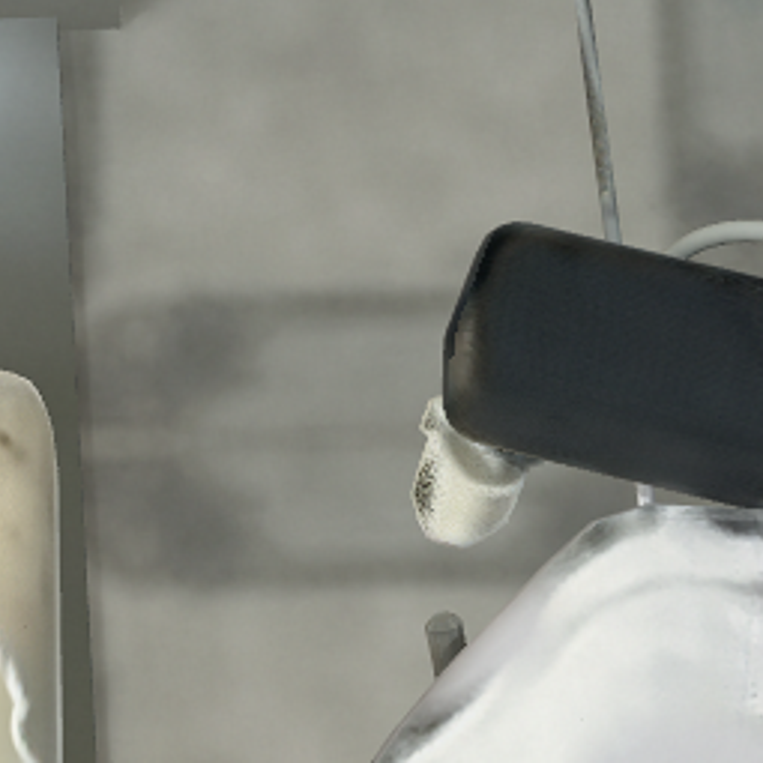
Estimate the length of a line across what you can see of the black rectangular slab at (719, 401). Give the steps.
True span: about 5.2 cm
Edge pixels: (697, 496), (749, 275)
Span in the image = sqrt((749 - 697)^2 + (496 - 275)^2) = 227 px
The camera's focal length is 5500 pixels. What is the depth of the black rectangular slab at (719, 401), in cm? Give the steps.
Depth = focal length * true span / span in the image = 5500 * 5.2 / 227 = 126.0 cm
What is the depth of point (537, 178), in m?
2.307
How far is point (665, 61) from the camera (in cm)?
233.0
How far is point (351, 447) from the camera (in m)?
2.252
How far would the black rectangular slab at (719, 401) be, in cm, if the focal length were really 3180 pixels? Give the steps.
Depth = focal length * true span / span in the image = 3180 * 5.2 / 227 = 72.8 cm
